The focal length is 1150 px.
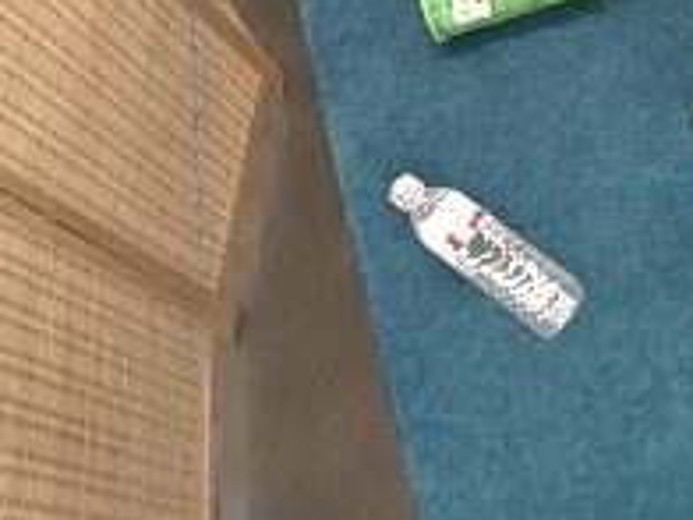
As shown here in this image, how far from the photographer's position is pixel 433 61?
1.27 m

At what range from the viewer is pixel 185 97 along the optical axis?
2.00 meters

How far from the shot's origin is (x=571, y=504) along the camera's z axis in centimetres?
105.3

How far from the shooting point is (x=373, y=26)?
1.32 meters

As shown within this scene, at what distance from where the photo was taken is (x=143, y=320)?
187.9cm

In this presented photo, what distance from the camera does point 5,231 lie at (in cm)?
159.7

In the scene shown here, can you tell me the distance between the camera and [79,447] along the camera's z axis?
5.463 feet

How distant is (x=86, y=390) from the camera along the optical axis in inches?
67.09

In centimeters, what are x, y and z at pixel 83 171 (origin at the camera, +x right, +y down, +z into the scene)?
(-39.0, -13.7, 175.6)
